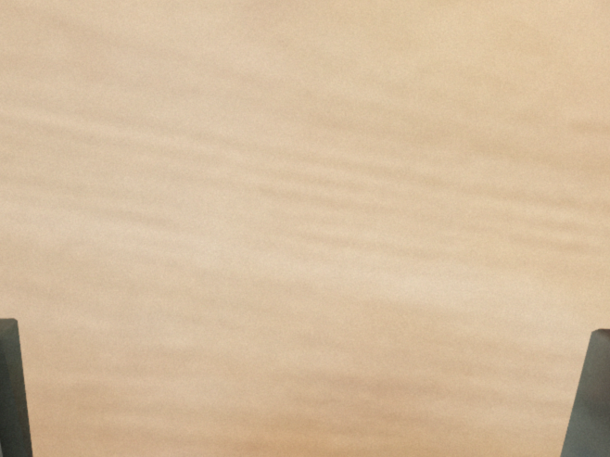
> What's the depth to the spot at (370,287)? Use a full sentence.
The camera is separated from the spot at (370,287) by 10.5 inches.
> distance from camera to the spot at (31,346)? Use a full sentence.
Measured from the camera, the spot at (31,346) is 11.1 inches away.
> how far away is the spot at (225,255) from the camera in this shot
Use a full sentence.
Relative to the camera, the spot at (225,255) sits at a depth of 10.3 inches.
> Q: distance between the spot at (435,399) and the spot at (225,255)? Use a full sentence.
The segment joining the spot at (435,399) and the spot at (225,255) has a length of 2.7 inches.
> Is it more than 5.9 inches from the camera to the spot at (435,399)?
Yes.
